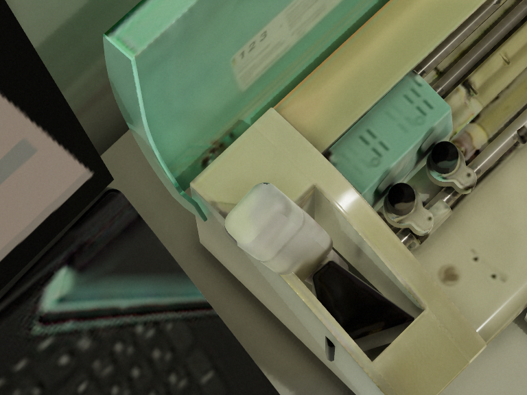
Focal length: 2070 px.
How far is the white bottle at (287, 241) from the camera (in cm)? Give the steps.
Actual span: about 3.8 cm
Endpoints: (267, 266), (310, 216)
Apparent span = sqrt((310 - 267)^2 + (266 - 216)^2) = 66 px
Depth = focal length * actual span / apparent span = 2070 * 3.8 / 66 = 119.2 cm
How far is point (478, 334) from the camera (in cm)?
126.5
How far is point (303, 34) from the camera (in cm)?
128.8
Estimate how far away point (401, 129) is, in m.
1.27
